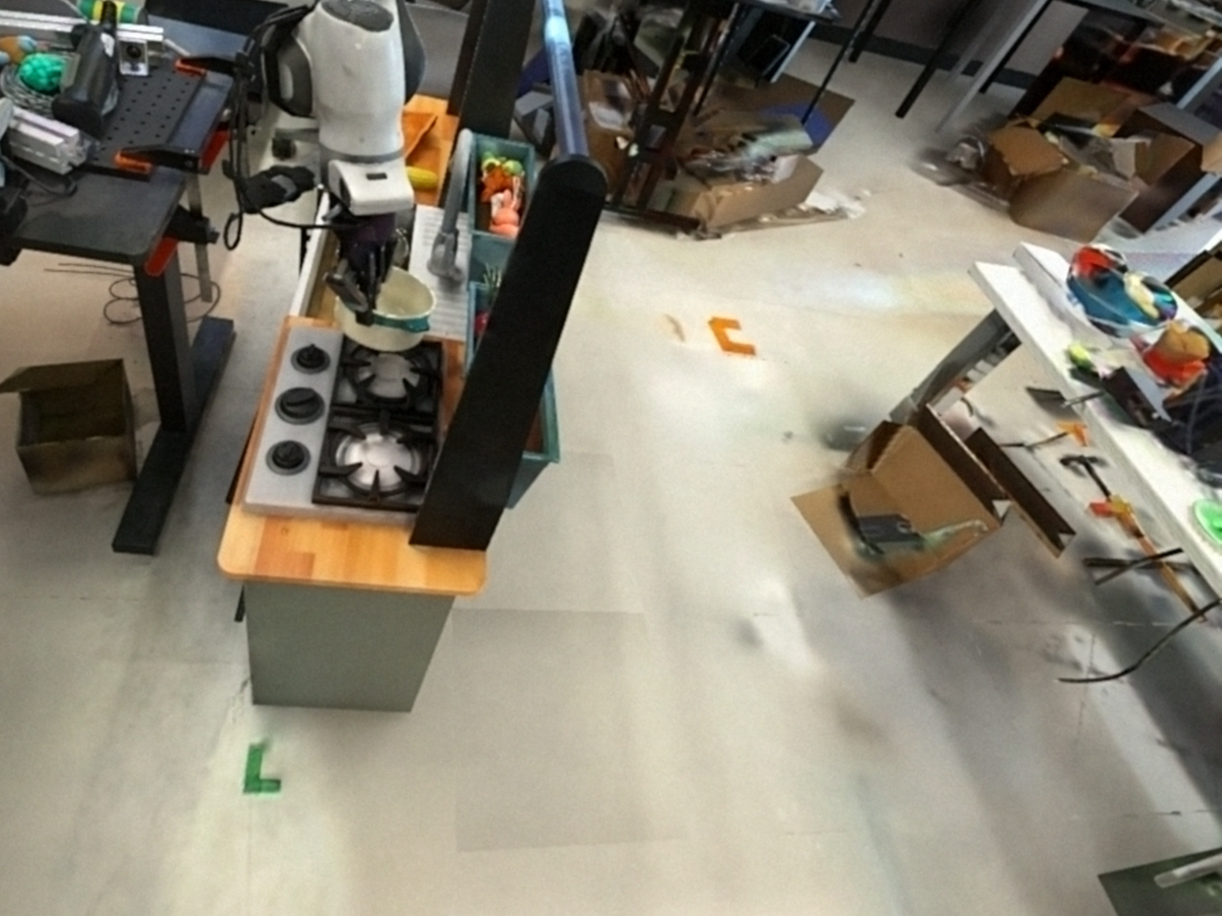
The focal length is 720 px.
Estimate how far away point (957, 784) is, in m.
1.405
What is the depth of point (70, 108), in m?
0.894
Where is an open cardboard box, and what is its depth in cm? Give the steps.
Location: (61, 445)
Edges: (55, 364), (74, 489)
Size in the image = √((74 − 55)² + (489 − 364)²) = 126 px
Real size ≈ 23.8 cm
Depth = focal length × real size / size in the image = 720 × 23.8 / 126 = 136.0 cm
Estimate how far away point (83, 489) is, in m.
1.374
